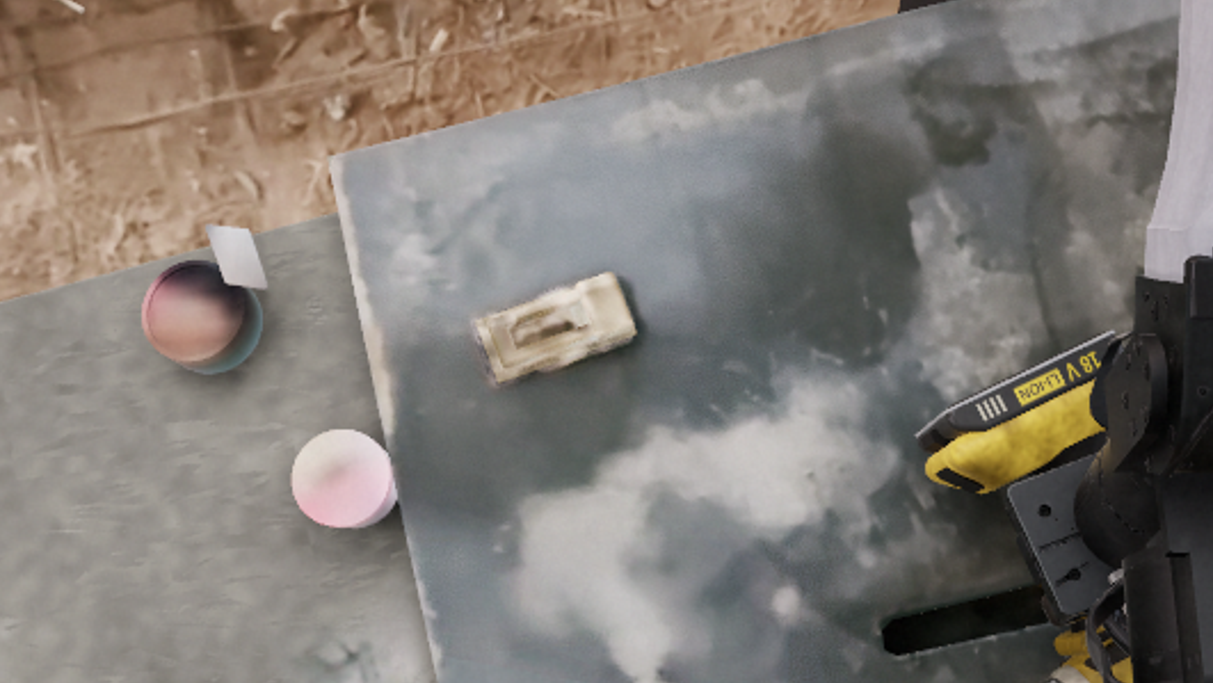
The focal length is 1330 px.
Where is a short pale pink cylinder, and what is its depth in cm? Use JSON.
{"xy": [352, 480], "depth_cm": 71.7}
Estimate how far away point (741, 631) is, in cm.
70.3
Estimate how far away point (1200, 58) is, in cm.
41.1
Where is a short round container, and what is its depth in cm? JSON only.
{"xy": [199, 314], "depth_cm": 73.7}
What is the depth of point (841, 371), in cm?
72.0
